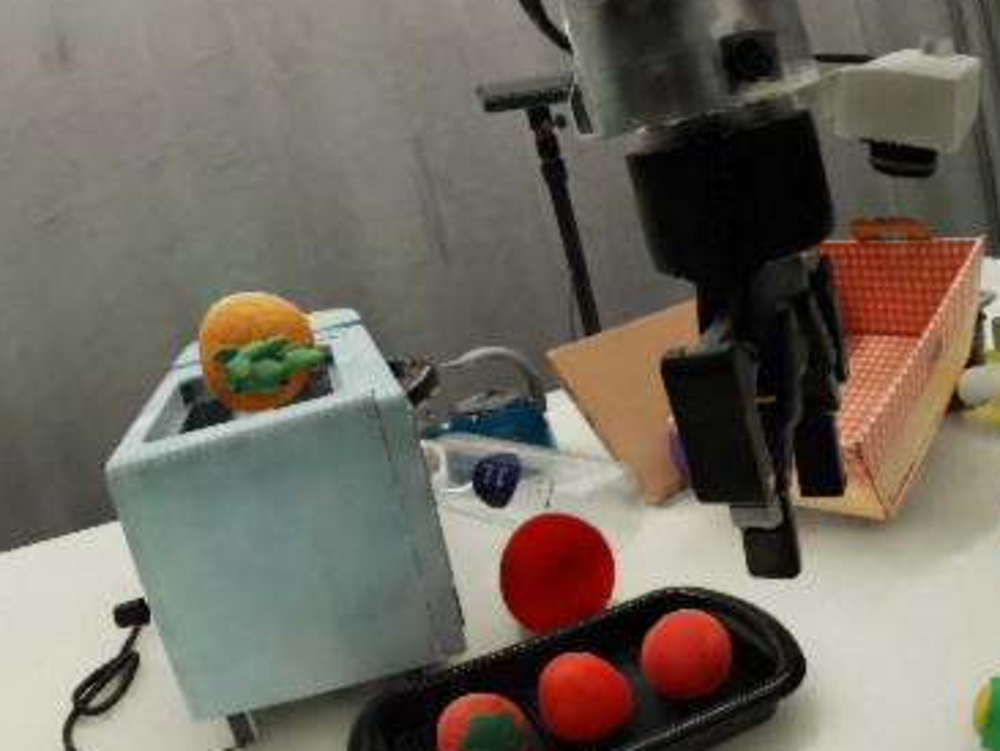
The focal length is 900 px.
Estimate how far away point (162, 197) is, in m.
1.47
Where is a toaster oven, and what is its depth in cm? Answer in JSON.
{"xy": [351, 585], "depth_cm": 51.9}
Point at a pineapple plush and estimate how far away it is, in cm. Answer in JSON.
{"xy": [263, 364], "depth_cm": 54.8}
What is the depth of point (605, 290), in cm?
172.1
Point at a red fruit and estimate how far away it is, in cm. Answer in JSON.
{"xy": [575, 678], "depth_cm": 44.8}
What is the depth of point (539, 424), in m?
0.92
